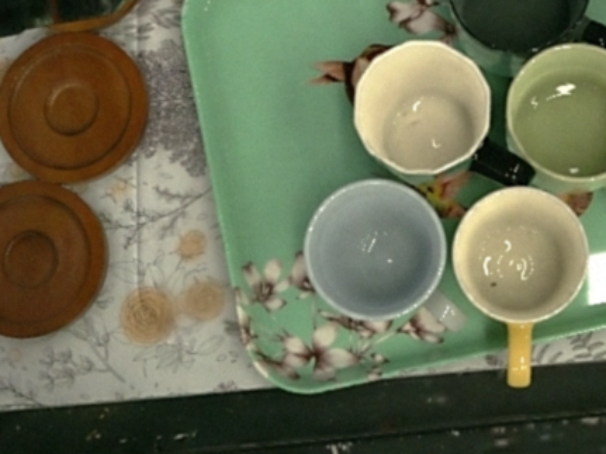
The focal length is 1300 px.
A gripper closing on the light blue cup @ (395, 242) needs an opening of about 8.7 cm.
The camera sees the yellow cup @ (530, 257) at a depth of 86.6 cm.
